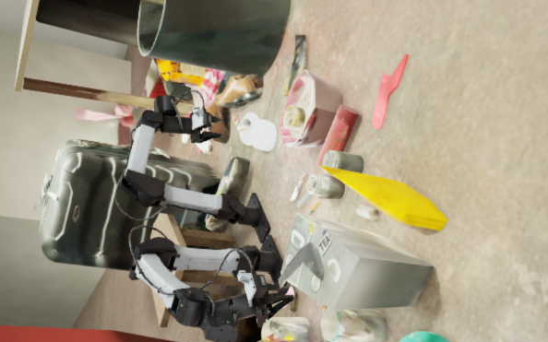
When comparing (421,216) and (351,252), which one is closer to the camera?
(351,252)

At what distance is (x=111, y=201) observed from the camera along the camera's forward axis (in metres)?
2.107

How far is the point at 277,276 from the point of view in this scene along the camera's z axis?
1777 mm

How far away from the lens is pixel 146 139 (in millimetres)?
1893

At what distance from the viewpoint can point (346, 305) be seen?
1.164 metres

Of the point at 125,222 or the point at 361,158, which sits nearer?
the point at 361,158

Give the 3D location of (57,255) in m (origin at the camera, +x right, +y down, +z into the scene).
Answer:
(-0.766, 0.301, 2.104)

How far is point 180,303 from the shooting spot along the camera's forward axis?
55.00 inches

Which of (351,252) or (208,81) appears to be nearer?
(351,252)

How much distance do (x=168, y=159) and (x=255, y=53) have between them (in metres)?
0.554

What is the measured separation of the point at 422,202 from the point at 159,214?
1.127 meters

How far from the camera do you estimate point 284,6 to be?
6.703ft

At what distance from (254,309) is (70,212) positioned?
943mm

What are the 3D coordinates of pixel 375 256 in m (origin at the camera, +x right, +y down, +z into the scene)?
(0.197, 0.165, 1.147)

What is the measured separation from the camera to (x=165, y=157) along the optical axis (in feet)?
7.598

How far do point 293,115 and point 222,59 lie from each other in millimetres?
512

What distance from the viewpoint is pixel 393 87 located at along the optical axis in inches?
56.63
